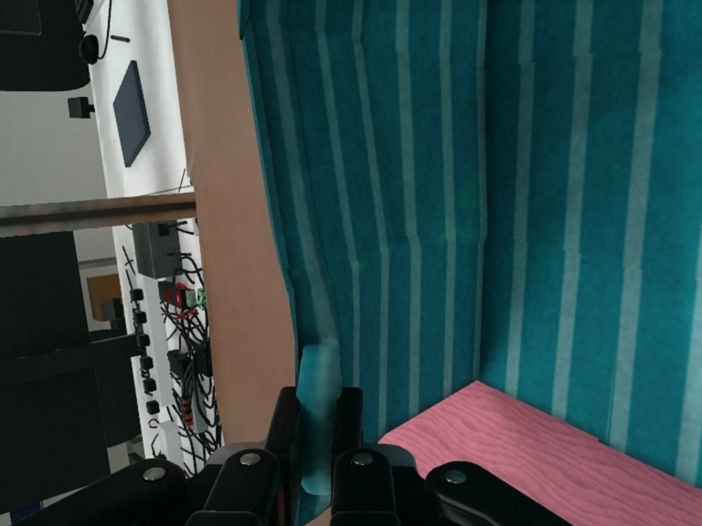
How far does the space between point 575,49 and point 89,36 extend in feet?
4.557

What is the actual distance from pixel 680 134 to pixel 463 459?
0.202 m

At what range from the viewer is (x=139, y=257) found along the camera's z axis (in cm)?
106.9

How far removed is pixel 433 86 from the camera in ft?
0.756

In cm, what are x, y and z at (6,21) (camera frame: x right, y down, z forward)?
(-70.5, -49.5, 114.0)

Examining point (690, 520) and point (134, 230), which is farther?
point (134, 230)

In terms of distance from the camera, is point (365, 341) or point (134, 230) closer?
point (365, 341)

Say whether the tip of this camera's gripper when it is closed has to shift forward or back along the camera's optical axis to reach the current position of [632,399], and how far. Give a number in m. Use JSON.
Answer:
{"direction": "forward", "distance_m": 0.054}

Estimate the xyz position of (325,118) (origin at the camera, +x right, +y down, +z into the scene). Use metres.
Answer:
(-0.008, -0.046, 0.178)

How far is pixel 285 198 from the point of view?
0.157m

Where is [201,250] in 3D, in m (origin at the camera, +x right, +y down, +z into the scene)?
(-0.244, -0.020, 0.909)

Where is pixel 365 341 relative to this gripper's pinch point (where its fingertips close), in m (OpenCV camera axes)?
(0.014, -0.018, 0.038)

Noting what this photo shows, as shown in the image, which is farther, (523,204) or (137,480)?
(523,204)

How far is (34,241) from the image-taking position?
3.883 ft

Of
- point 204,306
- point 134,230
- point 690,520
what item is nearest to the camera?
point 690,520

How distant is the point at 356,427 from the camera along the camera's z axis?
0.443ft

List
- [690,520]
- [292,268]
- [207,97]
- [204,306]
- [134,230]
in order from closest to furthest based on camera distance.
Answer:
1. [292,268]
2. [690,520]
3. [207,97]
4. [204,306]
5. [134,230]

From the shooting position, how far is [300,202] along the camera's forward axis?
163 millimetres

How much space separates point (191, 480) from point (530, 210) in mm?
182

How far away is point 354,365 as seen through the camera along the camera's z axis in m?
0.191

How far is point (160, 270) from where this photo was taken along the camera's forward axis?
3.300 feet

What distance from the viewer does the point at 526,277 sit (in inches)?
9.84

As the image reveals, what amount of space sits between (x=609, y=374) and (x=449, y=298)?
7.2 centimetres

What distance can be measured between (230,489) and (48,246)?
126.3cm

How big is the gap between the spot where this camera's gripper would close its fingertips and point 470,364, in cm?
13.1

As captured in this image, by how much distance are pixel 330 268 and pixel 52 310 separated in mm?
1224

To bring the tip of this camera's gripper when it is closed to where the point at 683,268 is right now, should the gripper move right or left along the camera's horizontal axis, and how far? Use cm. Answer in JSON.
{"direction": "right", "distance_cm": 12.4}
